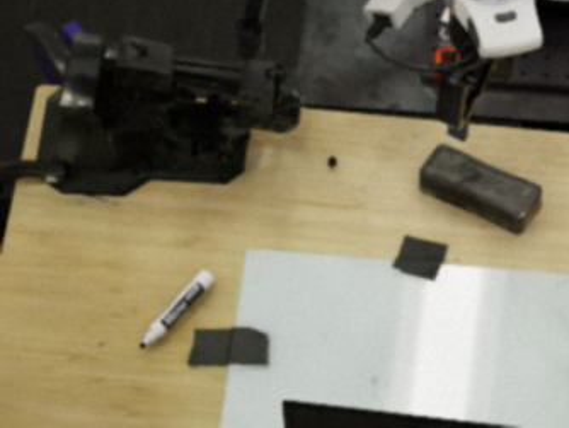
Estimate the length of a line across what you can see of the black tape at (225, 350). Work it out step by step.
Physical span ~ 7.8 cm
Edge pixels: (192, 347), (268, 347)
Apparent span = 268 - 192 = 76 px
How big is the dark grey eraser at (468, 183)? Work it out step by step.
Physical span ~ 13.1 cm
Edge pixels: (424, 163), (536, 214)
Apparent span = sqrt((536 - 424)**2 + (214 - 163)**2) = 123 px
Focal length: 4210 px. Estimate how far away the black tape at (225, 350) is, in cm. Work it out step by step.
Distance from the camera = focal length * physical span / apparent span = 4210 * 7.8 / 76 = 432.1 cm
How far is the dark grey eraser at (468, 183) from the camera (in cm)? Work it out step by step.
Distance from the camera = focal length * physical span / apparent span = 4210 * 13.1 / 123 = 448.4 cm
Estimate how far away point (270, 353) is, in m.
4.319
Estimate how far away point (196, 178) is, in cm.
446.5
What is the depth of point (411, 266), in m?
4.399
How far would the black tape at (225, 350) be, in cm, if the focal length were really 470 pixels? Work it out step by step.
Distance from the camera = focal length * physical span / apparent span = 470 * 7.8 / 76 = 48.2 cm
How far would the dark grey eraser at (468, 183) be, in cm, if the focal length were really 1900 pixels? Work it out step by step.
Distance from the camera = focal length * physical span / apparent span = 1900 * 13.1 / 123 = 202.4 cm
